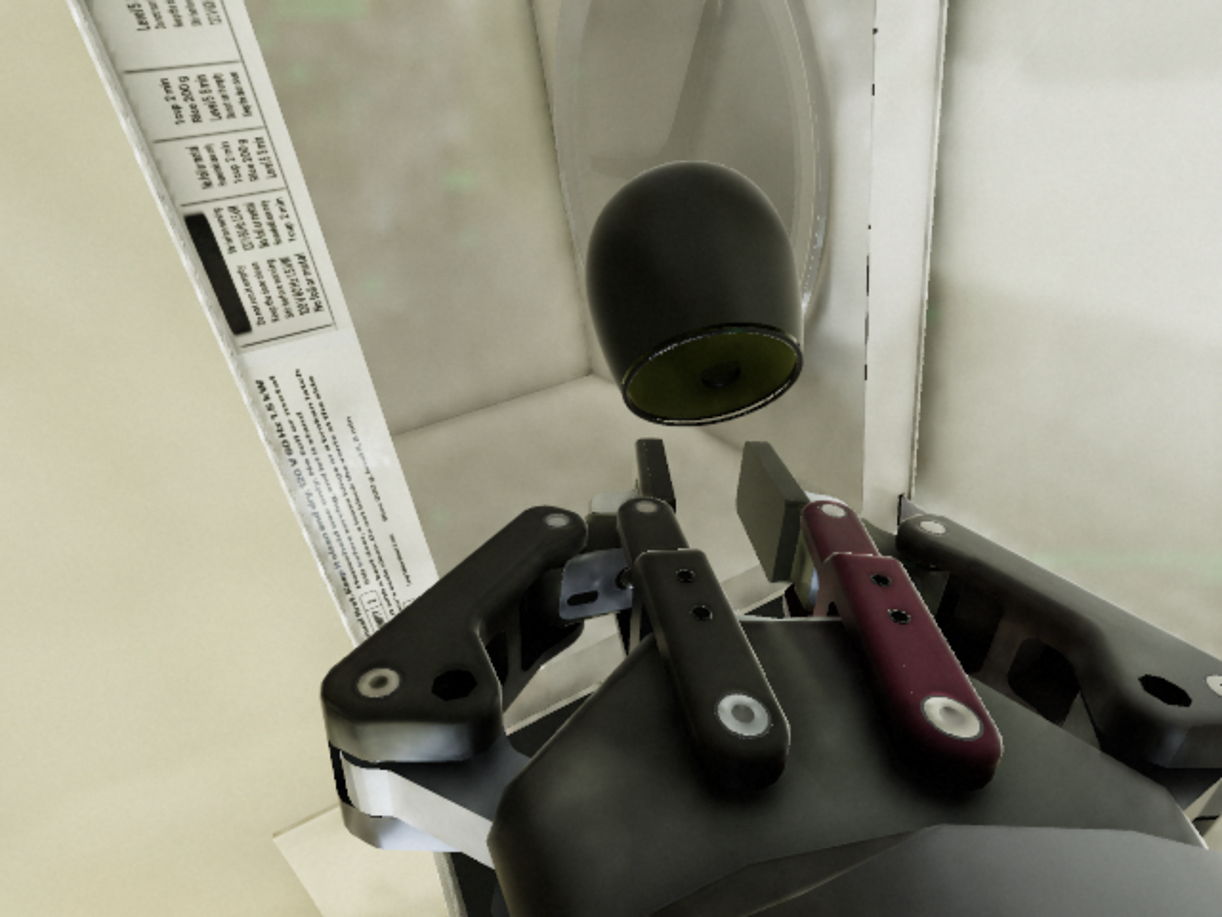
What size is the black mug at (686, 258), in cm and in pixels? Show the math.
Actual size ~ 12.8 cm
Endpoints: (667, 162), (719, 421)
Size in the image = sqrt((719 - 667)**2 + (421 - 162)**2) = 264 px
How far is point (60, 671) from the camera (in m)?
0.656
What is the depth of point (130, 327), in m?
0.579
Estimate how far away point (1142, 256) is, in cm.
23.6
